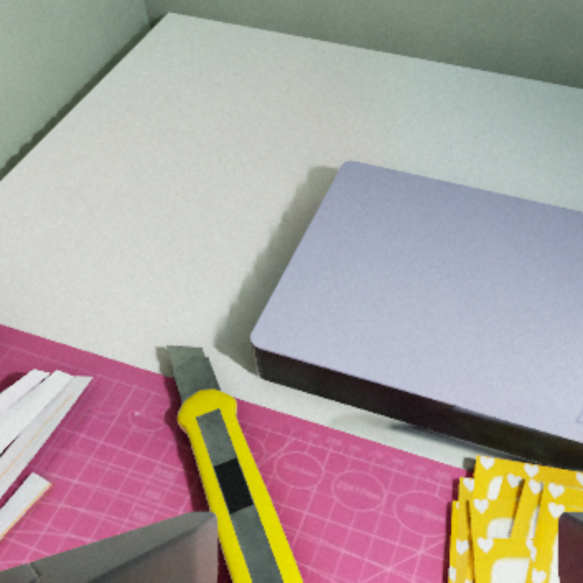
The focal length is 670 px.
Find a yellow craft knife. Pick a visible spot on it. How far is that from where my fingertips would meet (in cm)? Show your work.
Where the fingertips would meet: pixel (387, 550), depth ≈ 10.2 cm
Yellow craft knife: pixel (247, 526), depth ≈ 26.7 cm
Ahead = object depth − fingertip depth = 26.7 − 10.2 = 16.5 cm
Right of the fingertips ≈ -4.7 cm
Down from the fingertips ≈ 5.5 cm
Straight-line distance = √(ahead² + right² + down²) = √(16.5² + (-4.7)² + 5.5²) = 18.0 cm
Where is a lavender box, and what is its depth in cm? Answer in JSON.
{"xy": [541, 447], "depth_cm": 28.9}
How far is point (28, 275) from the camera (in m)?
0.372
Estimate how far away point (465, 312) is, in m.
0.317
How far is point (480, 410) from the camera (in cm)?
28.4
